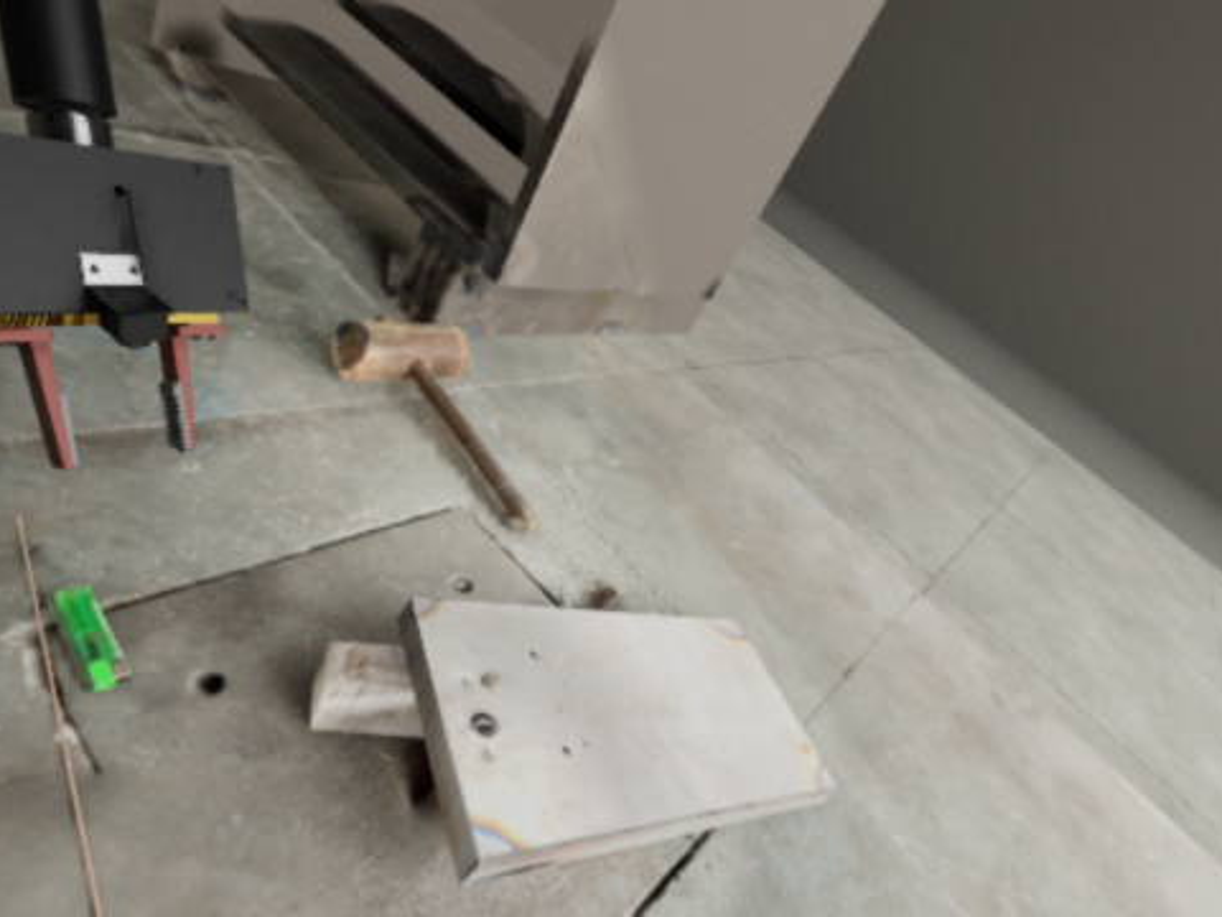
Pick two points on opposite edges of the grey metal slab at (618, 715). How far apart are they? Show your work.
Actual span ≈ 20.3 cm
Edge pixels: (595, 611), (648, 842)
Apparent span = √((648 - 595)² + (842 - 611)²) = 237 px
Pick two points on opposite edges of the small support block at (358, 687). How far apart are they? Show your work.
Actual span ≈ 7.1 cm
Edge pixels: (313, 685), (412, 691)
Apparent span = √((412 - 313)² + (691 - 685)²) = 99 px
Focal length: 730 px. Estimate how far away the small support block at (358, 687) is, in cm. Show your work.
Depth = focal length × actual span / apparent span = 730 × 7.1 / 99 = 52.4 cm
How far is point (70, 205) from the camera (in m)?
0.38
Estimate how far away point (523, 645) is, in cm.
58.1
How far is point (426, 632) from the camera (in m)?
0.53
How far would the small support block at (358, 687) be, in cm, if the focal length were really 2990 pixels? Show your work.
Depth = focal length × actual span / apparent span = 2990 × 7.1 / 99 = 214.4 cm
